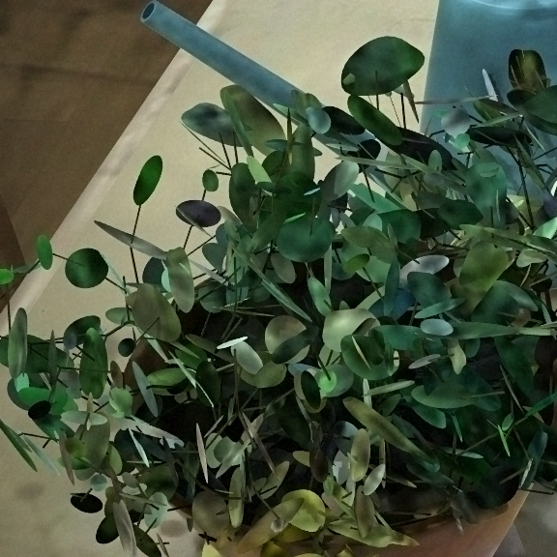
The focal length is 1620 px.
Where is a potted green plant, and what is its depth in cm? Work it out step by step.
Position in the image: (233, 381)
Edge pixels: (495, 91), (495, 553)
Span in pixels = 553 - 91 = 462 px
Actual span ≈ 20.9 cm
Depth = focal length · actual span / span in pixels = 1620 · 20.9 / 462 = 73.3 cm
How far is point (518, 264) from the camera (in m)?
0.638
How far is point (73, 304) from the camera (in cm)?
94.6
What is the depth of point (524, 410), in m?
0.644
